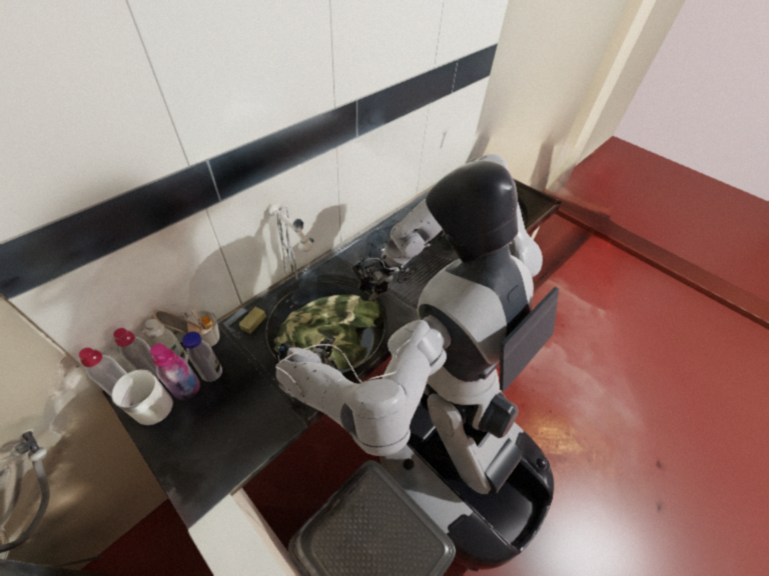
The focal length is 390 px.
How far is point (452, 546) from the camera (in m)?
1.272
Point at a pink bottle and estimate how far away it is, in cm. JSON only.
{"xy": [189, 385], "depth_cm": 116.3}
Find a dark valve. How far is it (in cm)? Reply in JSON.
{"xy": [30, 445], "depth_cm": 107.8}
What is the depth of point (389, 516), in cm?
129.8
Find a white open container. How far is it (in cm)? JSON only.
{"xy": [154, 406], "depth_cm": 109.6}
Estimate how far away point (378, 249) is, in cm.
181.8
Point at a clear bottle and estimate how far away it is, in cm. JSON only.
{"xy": [203, 361], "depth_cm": 115.0}
